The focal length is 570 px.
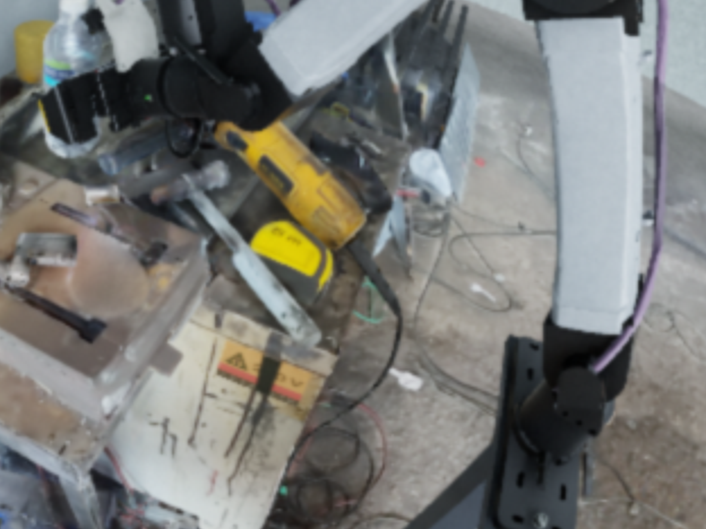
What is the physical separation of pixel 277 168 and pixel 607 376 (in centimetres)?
39.7

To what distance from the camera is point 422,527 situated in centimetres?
60.4

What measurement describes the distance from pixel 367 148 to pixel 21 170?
1.660ft

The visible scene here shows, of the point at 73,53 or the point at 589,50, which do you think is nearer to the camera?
the point at 589,50

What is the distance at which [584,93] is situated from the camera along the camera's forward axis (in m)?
0.282

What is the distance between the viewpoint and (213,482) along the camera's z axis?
2.565ft

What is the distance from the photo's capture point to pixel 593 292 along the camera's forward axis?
33.7 centimetres

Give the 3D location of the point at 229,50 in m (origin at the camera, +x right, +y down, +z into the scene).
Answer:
(-0.095, -0.168, 0.418)

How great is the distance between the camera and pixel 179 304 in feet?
1.563

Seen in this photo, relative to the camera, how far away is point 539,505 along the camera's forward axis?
400mm

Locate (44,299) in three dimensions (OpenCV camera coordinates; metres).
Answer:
(-0.239, 0.030, 0.396)

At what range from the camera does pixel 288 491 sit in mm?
1309

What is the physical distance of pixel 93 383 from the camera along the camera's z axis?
363mm

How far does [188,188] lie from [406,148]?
42.4 centimetres

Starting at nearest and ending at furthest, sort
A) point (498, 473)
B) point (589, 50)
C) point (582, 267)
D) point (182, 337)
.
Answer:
point (589, 50)
point (582, 267)
point (498, 473)
point (182, 337)

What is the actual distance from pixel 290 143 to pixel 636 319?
0.409 meters
